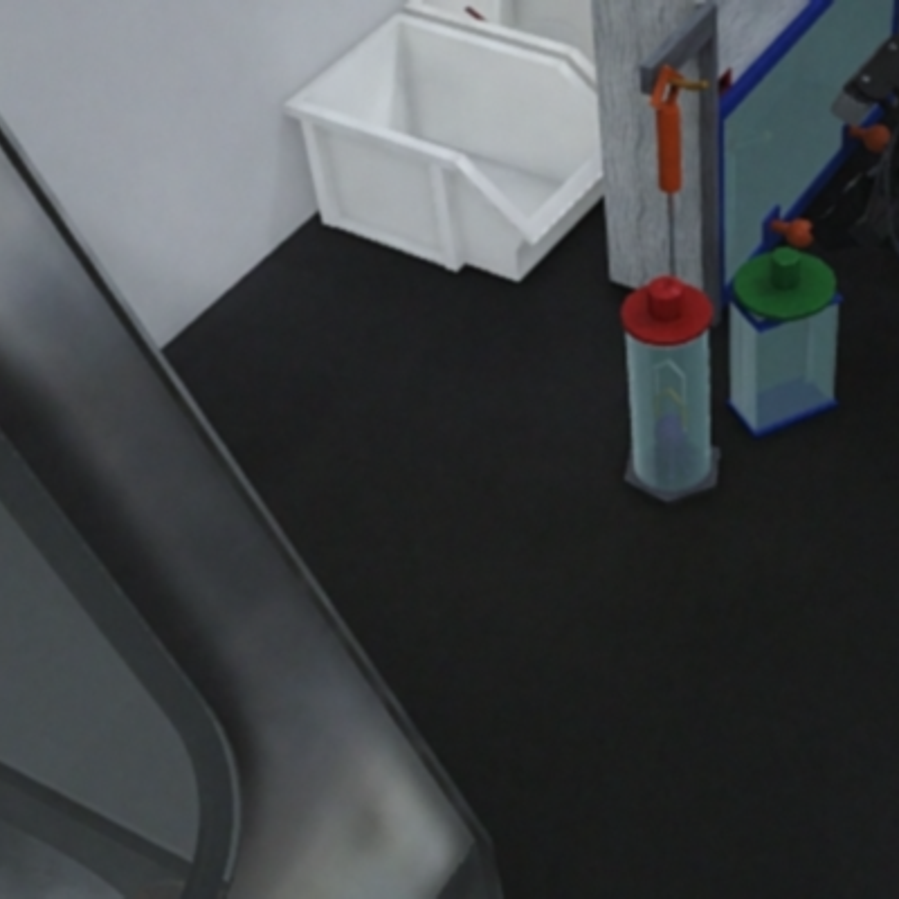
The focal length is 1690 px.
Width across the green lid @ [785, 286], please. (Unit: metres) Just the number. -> 0.068
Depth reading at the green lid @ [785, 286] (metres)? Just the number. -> 1.117
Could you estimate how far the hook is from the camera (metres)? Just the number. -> 1.061
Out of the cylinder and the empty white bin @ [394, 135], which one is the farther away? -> empty white bin
